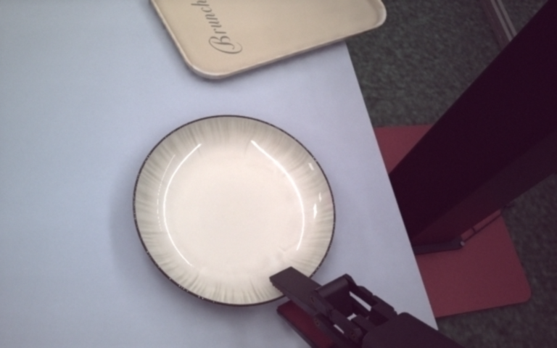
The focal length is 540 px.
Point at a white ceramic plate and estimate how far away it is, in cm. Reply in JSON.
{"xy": [202, 177], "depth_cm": 51.5}
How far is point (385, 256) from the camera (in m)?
0.534
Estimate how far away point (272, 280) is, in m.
0.455
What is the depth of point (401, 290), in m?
0.521
